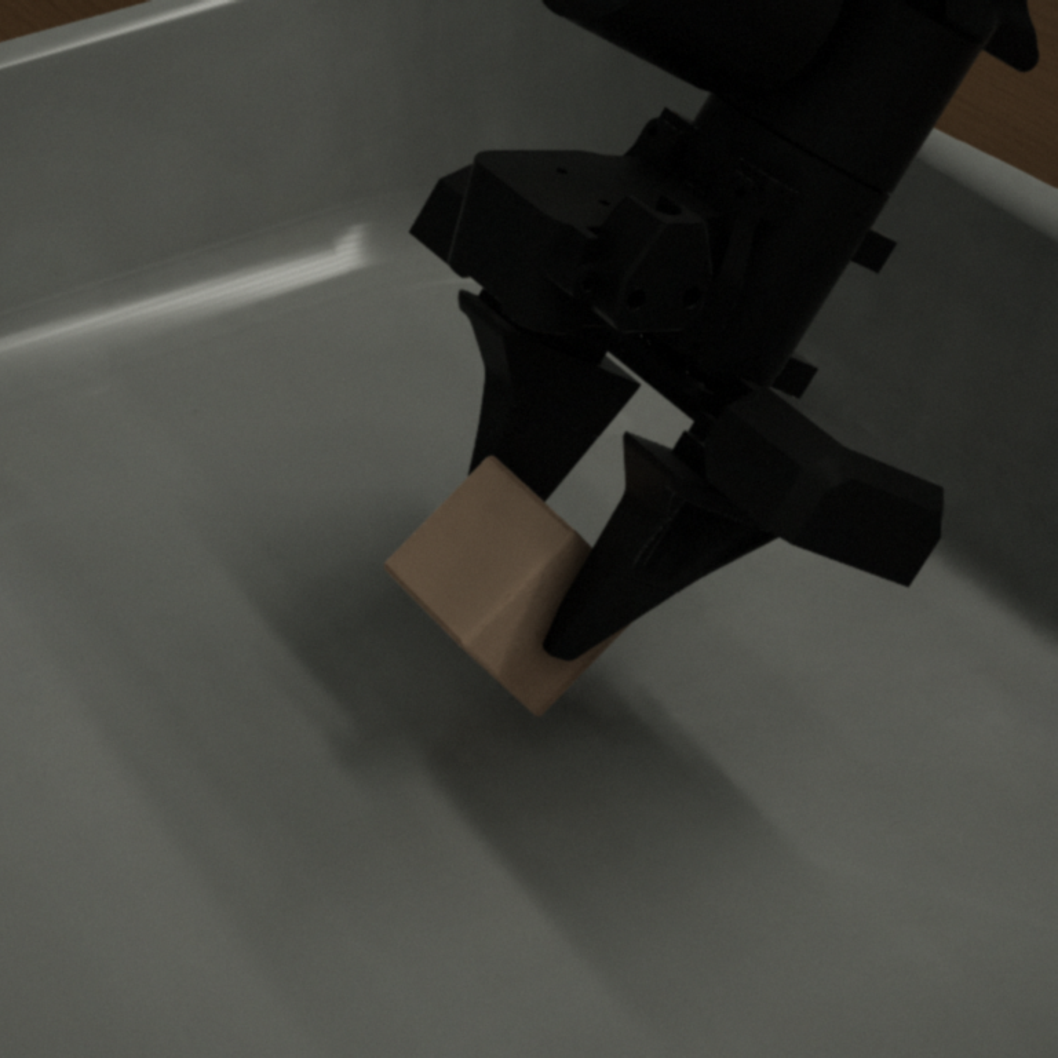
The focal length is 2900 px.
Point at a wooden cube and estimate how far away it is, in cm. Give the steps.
Position in the image: (473, 566)
Endpoints: (457, 644), (571, 527)
Apparent size = √((571 - 457)² + (644 - 527)²) = 163 px
True size ≈ 4.5 cm
Depth = focal length × true size / apparent size = 2900 × 4.5 / 163 = 80.1 cm
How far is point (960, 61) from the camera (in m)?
0.77
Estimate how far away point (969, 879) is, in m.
0.79
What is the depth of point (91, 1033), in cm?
75.2
